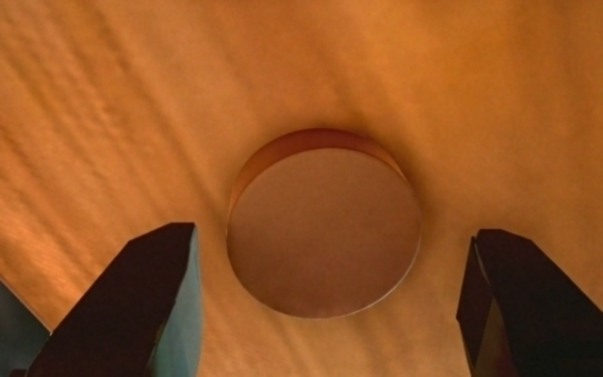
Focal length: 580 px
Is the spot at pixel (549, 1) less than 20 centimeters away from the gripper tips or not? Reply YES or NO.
YES
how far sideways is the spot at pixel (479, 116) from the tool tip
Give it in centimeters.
right by 3.1 centimeters
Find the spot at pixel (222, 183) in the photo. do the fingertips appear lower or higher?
lower
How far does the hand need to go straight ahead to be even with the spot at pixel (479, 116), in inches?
0.8 inches
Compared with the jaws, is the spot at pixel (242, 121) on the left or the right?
left
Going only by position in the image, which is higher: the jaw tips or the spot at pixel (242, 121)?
the spot at pixel (242, 121)
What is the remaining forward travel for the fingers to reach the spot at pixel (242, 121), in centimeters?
2.0 centimeters
